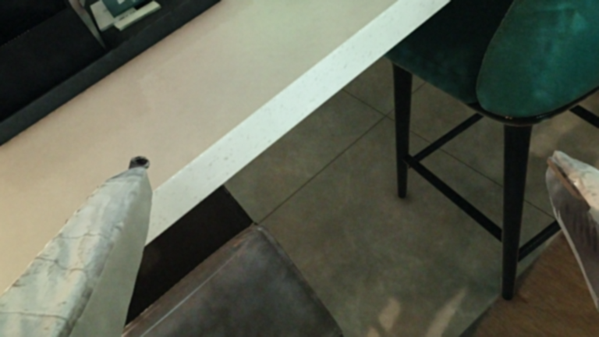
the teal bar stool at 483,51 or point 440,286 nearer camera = The teal bar stool at 483,51
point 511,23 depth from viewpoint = 21.3 inches
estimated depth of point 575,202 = 4.3 inches
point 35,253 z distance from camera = 14.1 inches
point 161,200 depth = 14.6 inches
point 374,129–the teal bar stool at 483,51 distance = 31.6 inches
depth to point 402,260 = 46.7 inches
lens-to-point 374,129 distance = 58.1 inches
